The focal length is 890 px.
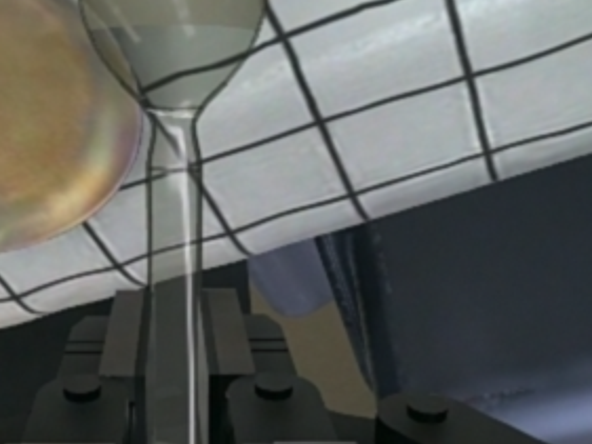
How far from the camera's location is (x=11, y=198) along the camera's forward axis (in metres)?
0.300

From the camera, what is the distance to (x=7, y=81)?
0.854 ft

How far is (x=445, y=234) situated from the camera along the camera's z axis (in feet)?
1.626

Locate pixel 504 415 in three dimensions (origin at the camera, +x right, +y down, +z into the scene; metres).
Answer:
(0.096, 0.091, 0.432)

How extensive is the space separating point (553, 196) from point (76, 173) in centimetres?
28.2

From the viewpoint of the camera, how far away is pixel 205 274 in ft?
1.712

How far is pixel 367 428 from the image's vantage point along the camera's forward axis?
0.118 meters

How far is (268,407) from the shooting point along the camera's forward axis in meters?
0.112

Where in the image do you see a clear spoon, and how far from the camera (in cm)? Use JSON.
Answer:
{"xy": [201, 19], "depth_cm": 14.0}

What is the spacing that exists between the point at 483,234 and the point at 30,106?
28.6cm

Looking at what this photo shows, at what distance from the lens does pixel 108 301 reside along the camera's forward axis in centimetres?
46.4

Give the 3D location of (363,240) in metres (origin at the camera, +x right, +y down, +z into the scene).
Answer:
(0.037, 0.011, 0.518)

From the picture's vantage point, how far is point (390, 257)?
499mm
